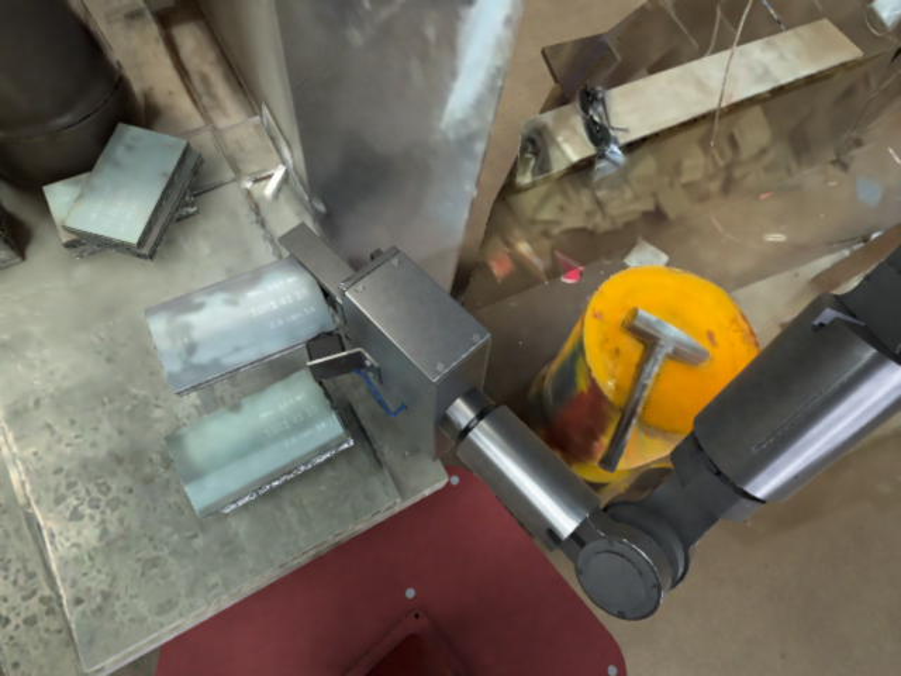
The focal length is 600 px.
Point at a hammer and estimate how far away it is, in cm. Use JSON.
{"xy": [648, 323], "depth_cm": 87.8}
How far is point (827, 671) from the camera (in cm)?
109.6
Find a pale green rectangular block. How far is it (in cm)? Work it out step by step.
Pixel: (248, 431)
Edges: (180, 480), (330, 404)
Span in the image = sqrt((330 - 180)^2 + (480 - 404)^2) = 168 px
True span: about 11.4 cm
Depth = focal length * true span / span in the image = 600 * 11.4 / 168 = 40.7 cm
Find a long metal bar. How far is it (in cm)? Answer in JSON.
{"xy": [665, 104], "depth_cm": 97.2}
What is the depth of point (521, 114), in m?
1.492
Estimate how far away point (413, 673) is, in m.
0.493
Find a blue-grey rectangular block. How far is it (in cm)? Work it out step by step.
Pixel: (238, 335)
Edges: (157, 354), (320, 289)
Span in the image = sqrt((320 - 157)^2 + (354 - 289)^2) = 175 px
True span: about 11.4 cm
Depth = focal length * true span / span in the image = 600 * 11.4 / 175 = 39.1 cm
